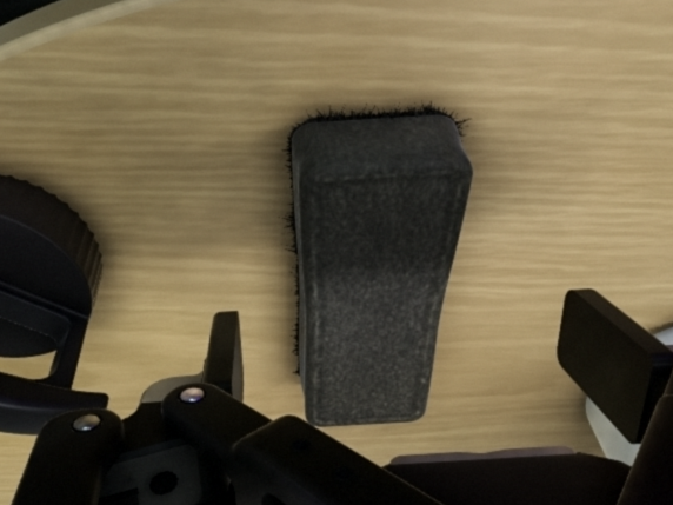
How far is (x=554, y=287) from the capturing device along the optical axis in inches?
9.92

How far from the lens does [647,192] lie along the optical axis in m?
0.226

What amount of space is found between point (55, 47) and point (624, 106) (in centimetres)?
17.2

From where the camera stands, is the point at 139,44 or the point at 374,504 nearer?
the point at 374,504

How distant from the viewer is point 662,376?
127 millimetres

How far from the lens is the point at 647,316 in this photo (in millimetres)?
268

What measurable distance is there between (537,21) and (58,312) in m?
0.174

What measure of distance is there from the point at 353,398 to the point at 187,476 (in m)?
0.136

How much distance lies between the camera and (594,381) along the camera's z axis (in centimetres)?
15.0

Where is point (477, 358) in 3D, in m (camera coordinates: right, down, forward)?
(0.061, 0.048, 0.276)

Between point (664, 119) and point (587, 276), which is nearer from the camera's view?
point (664, 119)

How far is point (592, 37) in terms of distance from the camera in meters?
0.187

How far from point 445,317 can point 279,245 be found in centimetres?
7.9

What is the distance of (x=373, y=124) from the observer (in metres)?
0.188

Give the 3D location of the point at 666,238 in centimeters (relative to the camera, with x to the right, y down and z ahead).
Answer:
(12.1, -0.4, 24.1)

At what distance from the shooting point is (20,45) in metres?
0.168

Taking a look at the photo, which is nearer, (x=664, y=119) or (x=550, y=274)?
(x=664, y=119)
